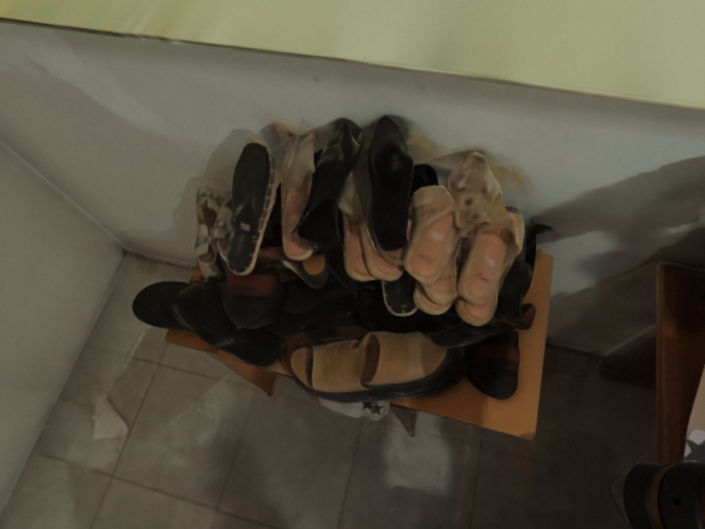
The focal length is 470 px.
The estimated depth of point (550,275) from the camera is 40.3 in.
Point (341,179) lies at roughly 32.2 in from the camera.
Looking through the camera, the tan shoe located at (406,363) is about 33.6 in away.
